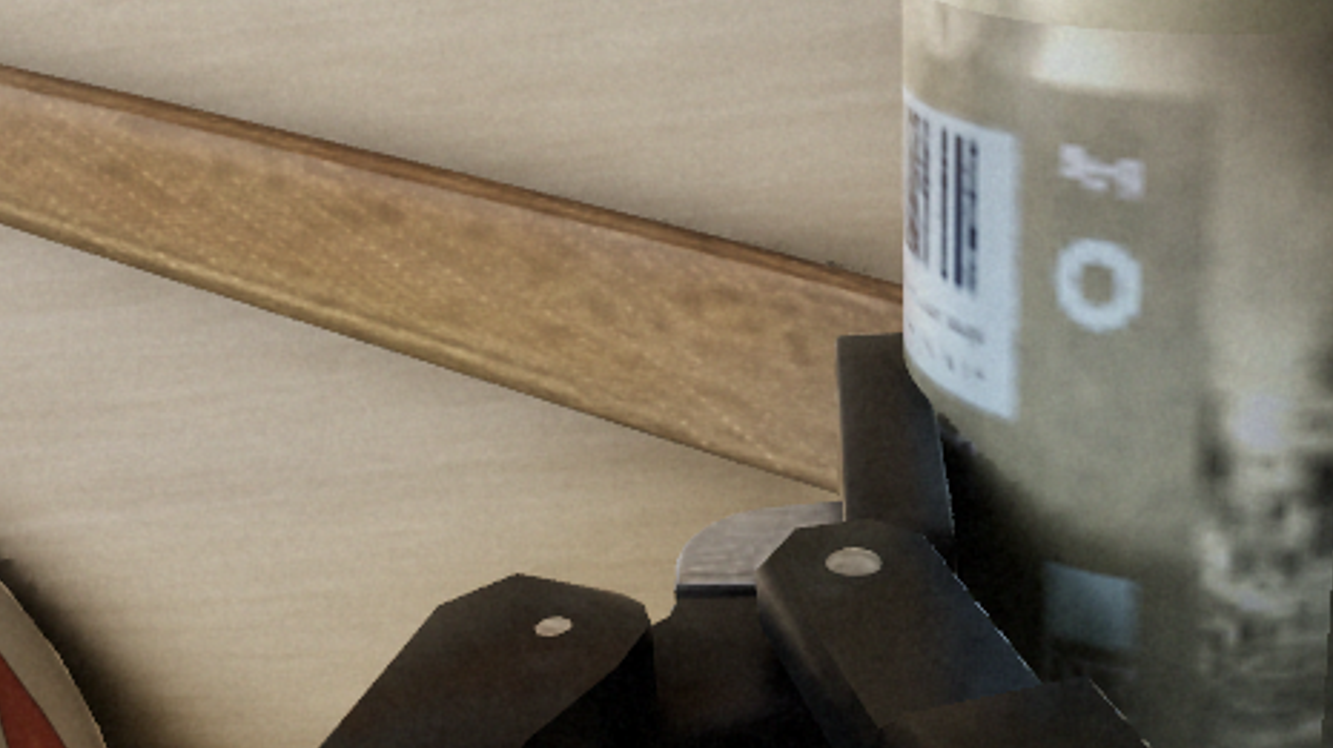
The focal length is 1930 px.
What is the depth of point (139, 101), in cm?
22.8
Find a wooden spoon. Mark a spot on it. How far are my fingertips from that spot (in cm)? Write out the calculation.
Where the fingertips would meet: pixel (1170, 416), depth ≈ 16.7 cm
Wooden spoon: pixel (612, 282), depth ≈ 21.8 cm
Ahead = object depth - fingertip depth = 21.8 - 16.7 = 5.1 cm
Right of the fingertips ≈ -5.1 cm
Down from the fingertips ≈ -0.9 cm
Straight-line distance = √(ahead² + right² + down²) = √(5.1² + (-5.1)² + (-0.9)²) = 7.3 cm
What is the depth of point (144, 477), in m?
0.256
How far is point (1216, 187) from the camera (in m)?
0.127
